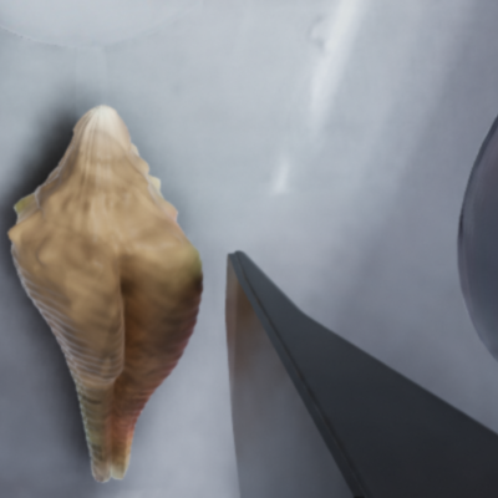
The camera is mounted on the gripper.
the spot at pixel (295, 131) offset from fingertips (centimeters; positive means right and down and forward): [+3.8, -2.2, +2.7]
